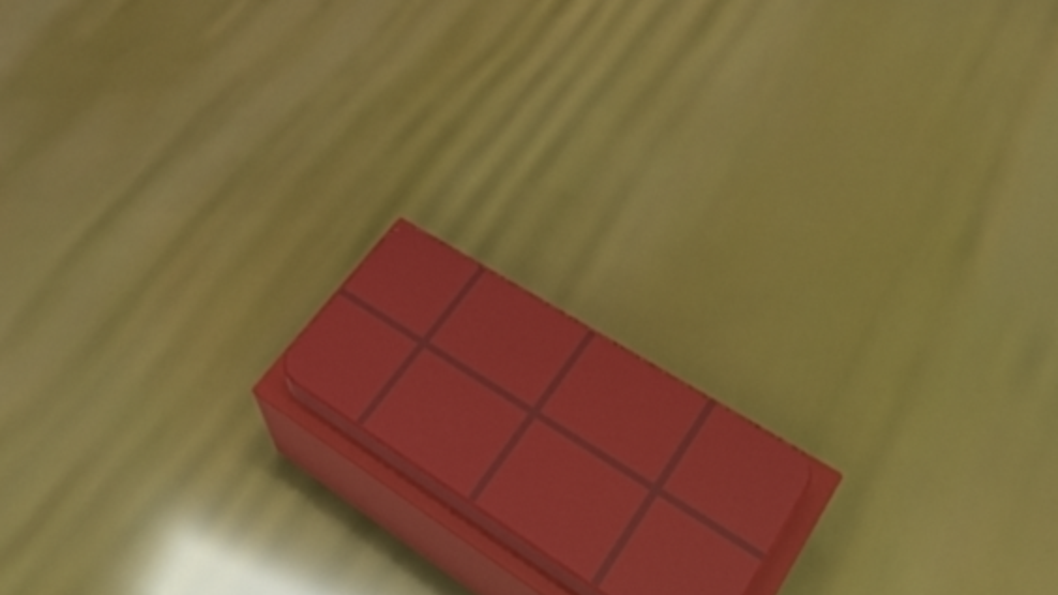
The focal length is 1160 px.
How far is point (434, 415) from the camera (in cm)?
13.7
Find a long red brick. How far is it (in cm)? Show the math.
Pixel: (529, 434)
Endpoints: (458, 581), (625, 347)
Size in the image = √((625 - 458)² + (581 - 347)²) = 287 px
Physical size ≈ 3.6 cm
Distance = focal length × physical size / size in the image = 1160 × 3.6 / 287 = 14.6 cm
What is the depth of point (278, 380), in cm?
14.7
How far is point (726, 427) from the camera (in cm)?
13.3
